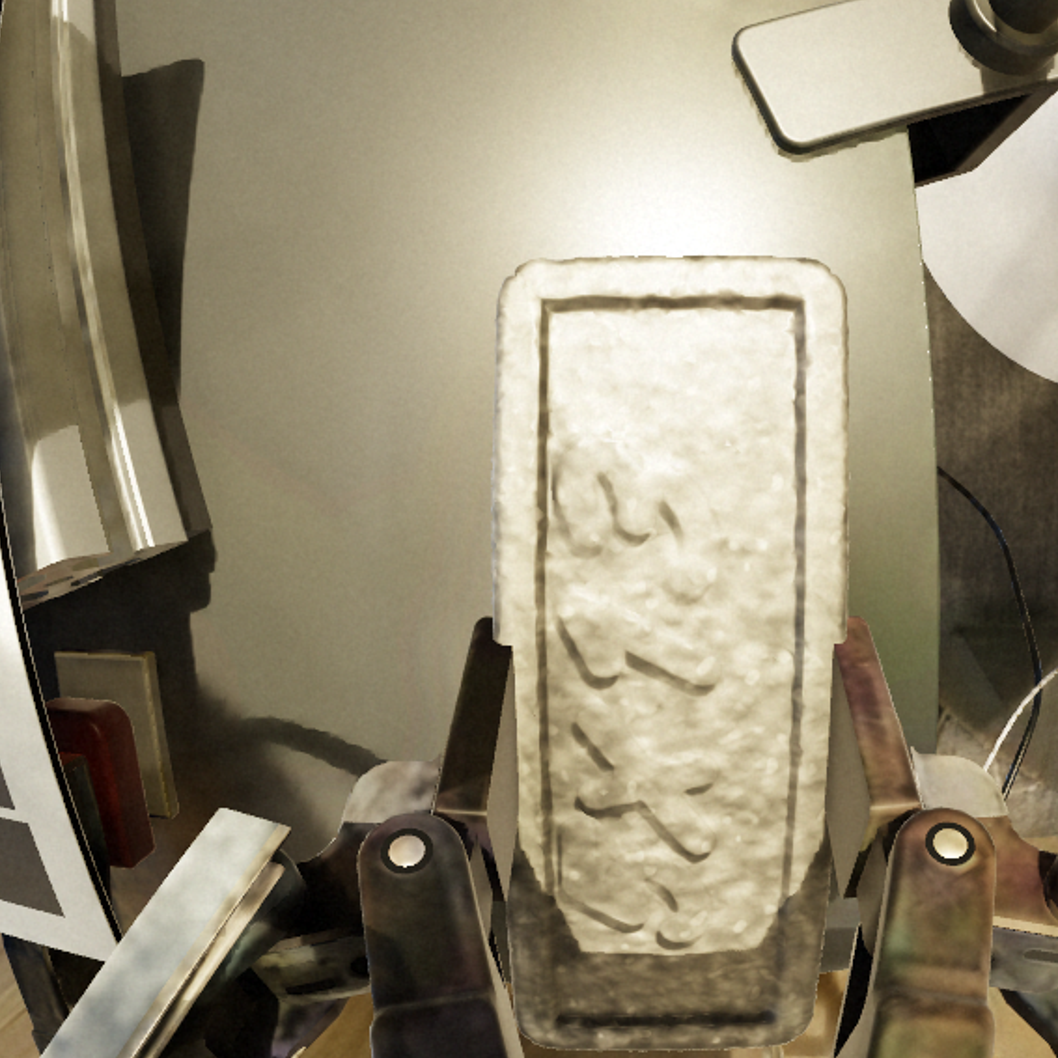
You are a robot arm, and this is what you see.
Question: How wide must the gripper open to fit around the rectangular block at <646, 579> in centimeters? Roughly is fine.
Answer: 5 cm

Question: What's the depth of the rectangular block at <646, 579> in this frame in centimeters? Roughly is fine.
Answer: 11 cm

